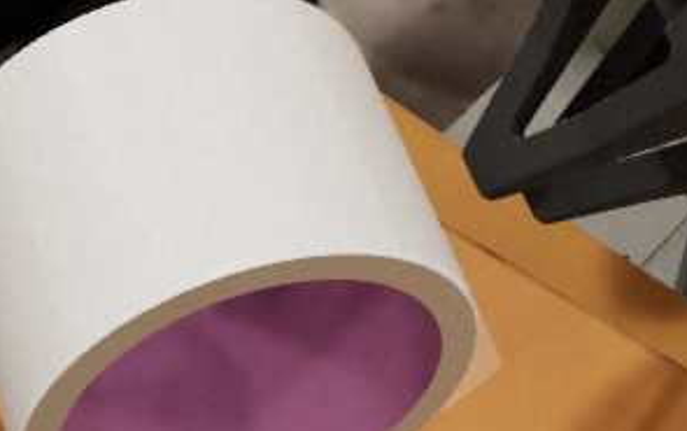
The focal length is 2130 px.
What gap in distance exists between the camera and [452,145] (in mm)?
718

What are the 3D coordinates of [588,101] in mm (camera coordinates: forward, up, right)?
(504, 27, 58)

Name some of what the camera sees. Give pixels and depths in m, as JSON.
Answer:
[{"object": "tape", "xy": [145, 108], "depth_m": 0.431}]

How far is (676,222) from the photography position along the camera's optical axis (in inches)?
51.27

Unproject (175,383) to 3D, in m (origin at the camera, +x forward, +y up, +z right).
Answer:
(0.501, -0.039, -0.039)

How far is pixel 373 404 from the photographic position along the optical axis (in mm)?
484

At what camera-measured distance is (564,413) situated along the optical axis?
60.7 centimetres

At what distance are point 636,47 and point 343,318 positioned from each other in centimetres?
9.4

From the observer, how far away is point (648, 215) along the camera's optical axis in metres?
1.305

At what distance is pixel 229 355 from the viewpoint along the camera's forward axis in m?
0.506

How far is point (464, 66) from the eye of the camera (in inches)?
66.52

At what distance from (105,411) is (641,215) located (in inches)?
33.63

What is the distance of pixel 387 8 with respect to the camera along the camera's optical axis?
5.658 ft
